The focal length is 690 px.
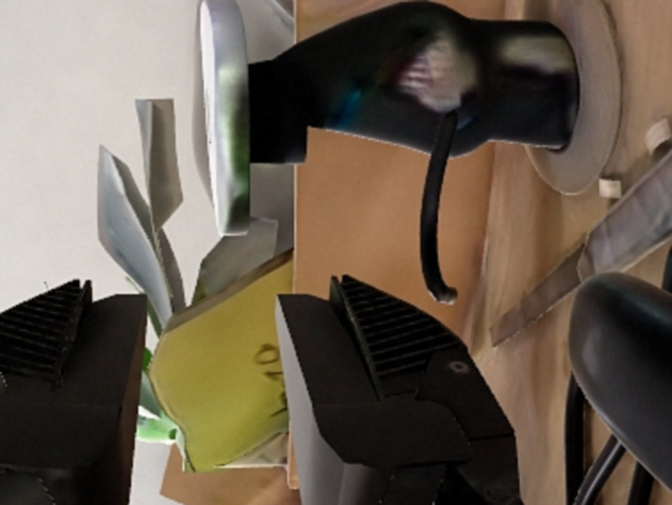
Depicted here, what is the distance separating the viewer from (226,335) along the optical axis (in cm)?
38.4

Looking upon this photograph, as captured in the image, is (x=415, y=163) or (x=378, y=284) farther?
(x=378, y=284)

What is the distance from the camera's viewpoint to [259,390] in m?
0.425

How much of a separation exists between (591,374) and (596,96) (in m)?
0.121

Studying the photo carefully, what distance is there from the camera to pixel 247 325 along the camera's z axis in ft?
1.267

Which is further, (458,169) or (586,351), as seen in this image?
(458,169)

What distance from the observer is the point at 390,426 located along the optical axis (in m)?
0.124

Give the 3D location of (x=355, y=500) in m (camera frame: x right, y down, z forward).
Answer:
(0.005, 0.044, 0.117)

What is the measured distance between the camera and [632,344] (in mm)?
145

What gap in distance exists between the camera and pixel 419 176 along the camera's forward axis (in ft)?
1.174

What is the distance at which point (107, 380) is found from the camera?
5.22 inches

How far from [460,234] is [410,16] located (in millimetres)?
160

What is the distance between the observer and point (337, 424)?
12.3 centimetres

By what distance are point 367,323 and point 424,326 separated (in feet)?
0.045

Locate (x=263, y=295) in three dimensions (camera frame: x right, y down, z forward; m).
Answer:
(-0.040, 0.024, 0.379)

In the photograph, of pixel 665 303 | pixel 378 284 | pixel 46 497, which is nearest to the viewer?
pixel 46 497

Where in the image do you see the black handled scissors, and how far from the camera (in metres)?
(637, 504), 0.227 metres

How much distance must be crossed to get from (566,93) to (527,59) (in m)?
0.020
